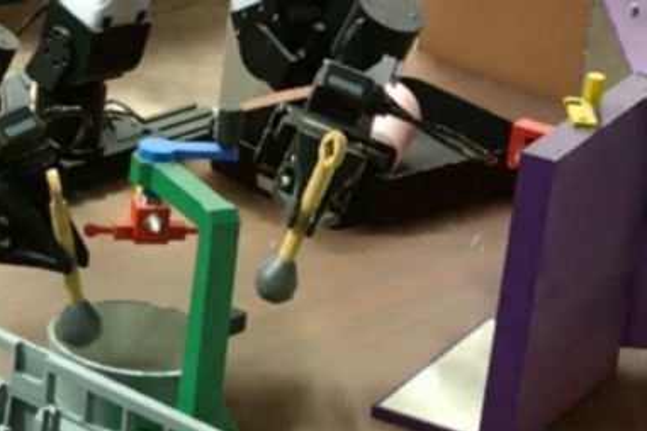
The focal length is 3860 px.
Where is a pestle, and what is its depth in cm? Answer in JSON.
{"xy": [78, 319], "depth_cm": 292.6}
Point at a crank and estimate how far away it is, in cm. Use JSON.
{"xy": [228, 148], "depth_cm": 288.8}
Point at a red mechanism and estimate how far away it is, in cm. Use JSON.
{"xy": [141, 233], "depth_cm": 290.3}
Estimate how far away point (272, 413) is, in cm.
300.3
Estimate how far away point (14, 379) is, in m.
2.838
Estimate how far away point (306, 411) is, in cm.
301.2
